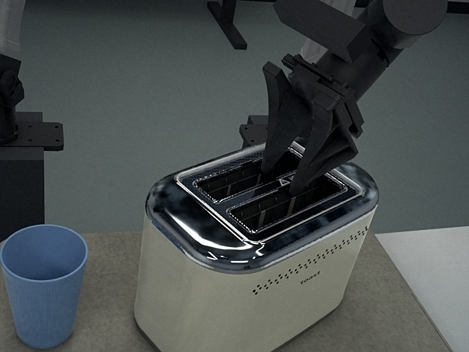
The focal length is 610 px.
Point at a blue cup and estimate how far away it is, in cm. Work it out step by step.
Pixel: (34, 264)
Edges: (25, 343), (49, 224)
Size in the image = sqrt((49 - 25)^2 + (343 - 224)^2) = 121 px
True size ≈ 12.3 cm
Distance = focal length * true size / size in the image = 610 * 12.3 / 121 = 62.0 cm
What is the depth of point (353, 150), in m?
0.62
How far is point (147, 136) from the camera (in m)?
2.49
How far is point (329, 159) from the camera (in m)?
0.63
